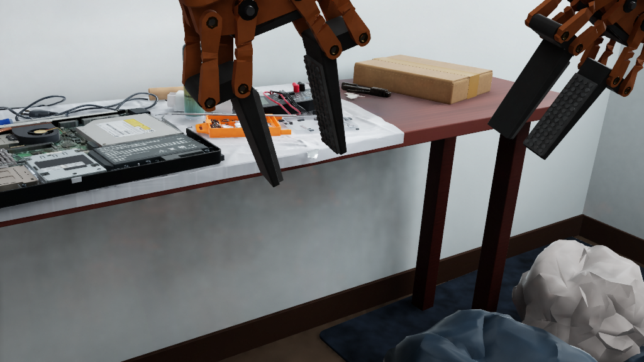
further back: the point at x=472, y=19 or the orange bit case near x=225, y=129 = point at x=472, y=19
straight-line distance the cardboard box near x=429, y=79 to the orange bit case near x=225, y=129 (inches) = 20
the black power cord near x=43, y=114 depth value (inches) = 40
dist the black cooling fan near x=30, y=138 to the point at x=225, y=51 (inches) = 26
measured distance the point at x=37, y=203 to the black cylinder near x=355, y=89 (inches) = 30
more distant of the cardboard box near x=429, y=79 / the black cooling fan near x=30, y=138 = cardboard box
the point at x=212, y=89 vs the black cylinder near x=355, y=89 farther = black cylinder near x=355, y=89
